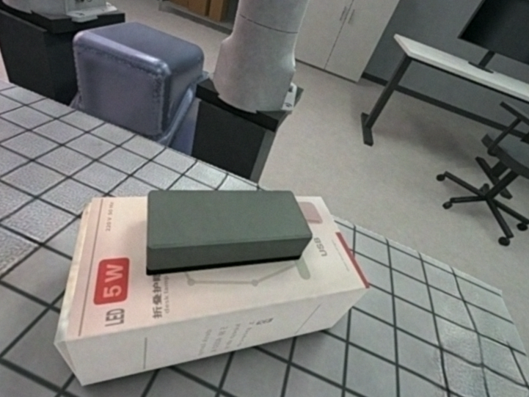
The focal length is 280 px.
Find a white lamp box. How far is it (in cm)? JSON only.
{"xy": [167, 313], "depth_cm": 16.2}
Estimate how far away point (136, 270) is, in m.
0.176
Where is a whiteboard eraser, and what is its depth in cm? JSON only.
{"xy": [244, 220], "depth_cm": 19.2}
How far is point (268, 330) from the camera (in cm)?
21.6
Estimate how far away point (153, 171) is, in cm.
35.5
